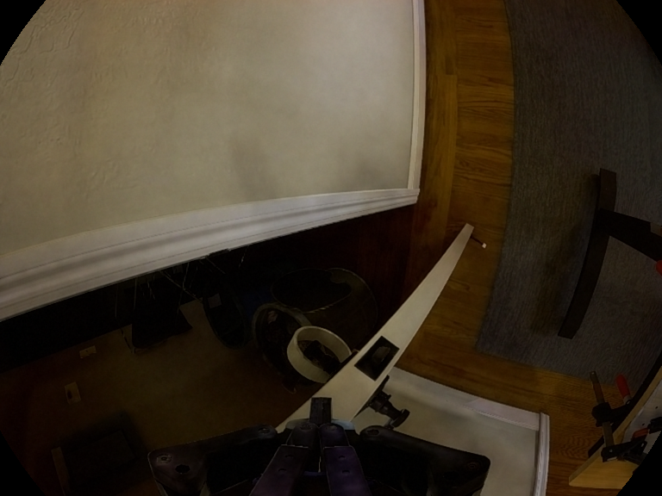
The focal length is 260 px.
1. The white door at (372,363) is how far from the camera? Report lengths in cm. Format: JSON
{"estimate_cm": 22.4}
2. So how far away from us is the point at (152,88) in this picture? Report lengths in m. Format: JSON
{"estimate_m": 0.214}
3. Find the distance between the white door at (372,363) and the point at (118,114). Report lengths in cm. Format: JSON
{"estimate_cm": 37.5}
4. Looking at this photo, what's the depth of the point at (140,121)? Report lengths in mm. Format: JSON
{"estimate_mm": 218}
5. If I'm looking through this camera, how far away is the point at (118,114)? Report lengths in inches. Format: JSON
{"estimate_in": 7.6}
